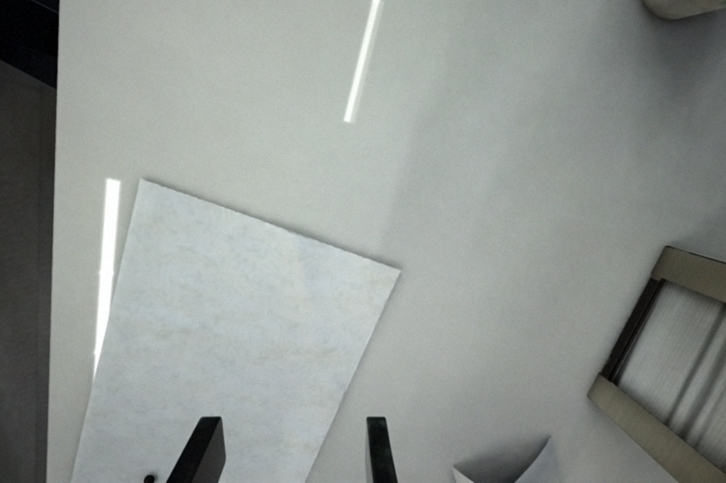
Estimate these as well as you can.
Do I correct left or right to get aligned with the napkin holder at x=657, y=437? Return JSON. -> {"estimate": "right"}
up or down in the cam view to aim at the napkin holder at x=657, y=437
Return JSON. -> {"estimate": "down"}
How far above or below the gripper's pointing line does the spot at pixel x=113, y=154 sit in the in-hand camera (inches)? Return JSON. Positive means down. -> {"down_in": -4.0}
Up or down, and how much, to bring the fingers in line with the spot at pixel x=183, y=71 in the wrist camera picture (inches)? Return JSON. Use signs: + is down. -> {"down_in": -5.9}
